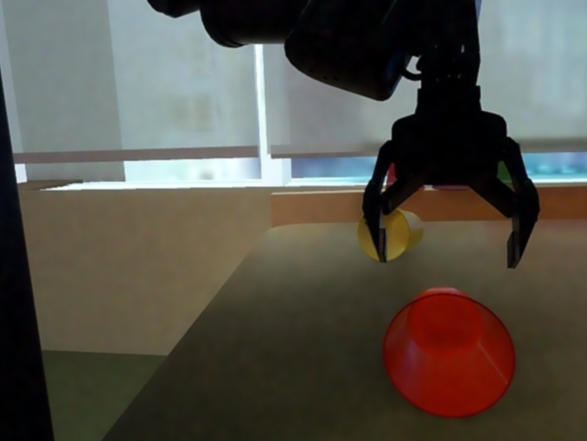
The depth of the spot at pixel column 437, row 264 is 0.614 metres.
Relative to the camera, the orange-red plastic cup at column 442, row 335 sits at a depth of 0.364 metres.
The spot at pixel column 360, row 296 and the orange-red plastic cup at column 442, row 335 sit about 0.149 metres from each other.
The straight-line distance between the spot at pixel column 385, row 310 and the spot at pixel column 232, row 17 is 0.352 metres.
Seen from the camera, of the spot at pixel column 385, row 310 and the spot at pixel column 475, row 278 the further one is the spot at pixel column 475, row 278.
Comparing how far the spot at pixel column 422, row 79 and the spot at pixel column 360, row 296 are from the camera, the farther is the spot at pixel column 360, row 296.
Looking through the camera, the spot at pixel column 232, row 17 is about 0.516 metres away.
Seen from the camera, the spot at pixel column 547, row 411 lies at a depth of 0.290 metres.
